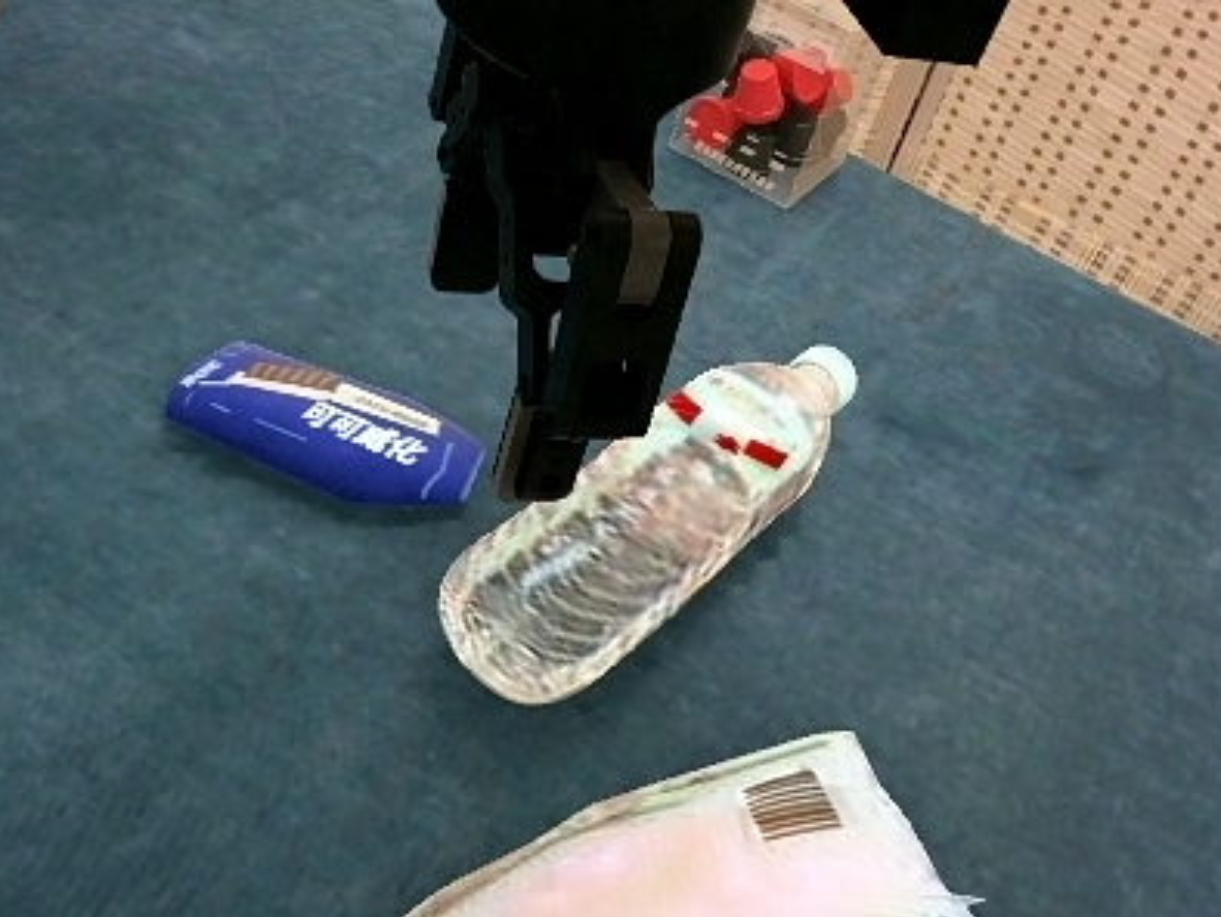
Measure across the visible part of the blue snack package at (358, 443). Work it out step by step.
Physical size: about 12.1 cm
Opposite edges: (179, 381), (472, 483)
Size in pixels = sqrt((472 - 179)^2 + (483 - 381)^2) = 310 px
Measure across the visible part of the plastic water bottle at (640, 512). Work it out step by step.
Physical size: about 6.2 cm
Opposite edges: (598, 455), (697, 588)
Size in pixels = sqrt((697 - 598)^2 + (588 - 455)^2) = 166 px
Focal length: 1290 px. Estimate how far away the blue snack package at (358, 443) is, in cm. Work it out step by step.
Depth = focal length * physical size / size in pixels = 1290 * 12.1 / 310 = 50.4 cm
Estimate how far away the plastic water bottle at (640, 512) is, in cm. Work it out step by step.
Depth = focal length * physical size / size in pixels = 1290 * 6.2 / 166 = 48.2 cm
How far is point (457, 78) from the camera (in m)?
0.377
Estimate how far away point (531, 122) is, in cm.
30.9
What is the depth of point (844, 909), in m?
0.415
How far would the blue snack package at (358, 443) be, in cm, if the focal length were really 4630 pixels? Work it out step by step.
Depth = focal length * physical size / size in pixels = 4630 * 12.1 / 310 = 180.7 cm
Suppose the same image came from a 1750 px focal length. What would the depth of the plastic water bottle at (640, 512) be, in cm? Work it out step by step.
Depth = focal length * physical size / size in pixels = 1750 * 6.2 / 166 = 65.4 cm
